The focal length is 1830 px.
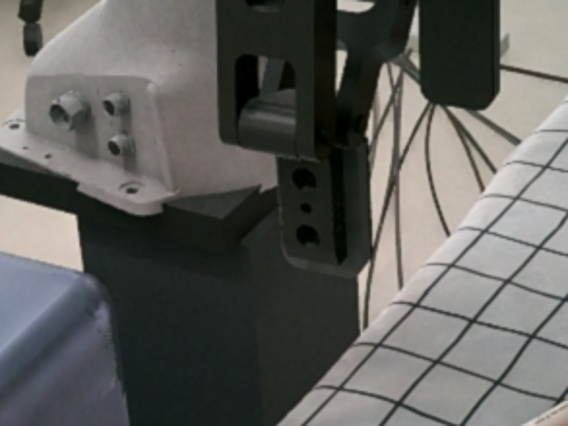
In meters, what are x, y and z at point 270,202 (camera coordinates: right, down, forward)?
(-0.009, -0.007, 1.211)

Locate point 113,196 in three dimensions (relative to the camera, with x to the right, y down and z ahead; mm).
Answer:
(-111, -11, 1190)

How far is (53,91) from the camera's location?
122.4 centimetres

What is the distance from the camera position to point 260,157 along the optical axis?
119.1cm

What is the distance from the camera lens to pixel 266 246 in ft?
3.933

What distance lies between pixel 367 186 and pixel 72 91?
783mm

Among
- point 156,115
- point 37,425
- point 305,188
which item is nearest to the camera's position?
point 305,188

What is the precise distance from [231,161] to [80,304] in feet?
0.484

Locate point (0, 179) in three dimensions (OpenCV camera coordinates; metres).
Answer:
(-0.193, -0.023, 1.247)

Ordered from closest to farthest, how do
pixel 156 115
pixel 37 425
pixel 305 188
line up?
pixel 305 188, pixel 37 425, pixel 156 115

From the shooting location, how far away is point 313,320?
4.214 ft

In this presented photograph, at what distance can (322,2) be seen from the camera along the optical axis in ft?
1.303

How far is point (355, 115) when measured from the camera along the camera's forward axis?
0.426m

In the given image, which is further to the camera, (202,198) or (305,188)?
(202,198)

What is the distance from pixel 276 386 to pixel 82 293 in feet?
0.650

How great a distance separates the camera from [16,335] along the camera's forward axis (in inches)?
42.11

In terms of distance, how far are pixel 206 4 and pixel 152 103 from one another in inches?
2.87

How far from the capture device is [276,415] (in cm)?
126.6

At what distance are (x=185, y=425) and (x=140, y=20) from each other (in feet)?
1.006

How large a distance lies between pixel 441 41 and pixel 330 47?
11.9 cm

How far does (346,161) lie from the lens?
0.437 m

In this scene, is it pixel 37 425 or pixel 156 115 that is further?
pixel 156 115
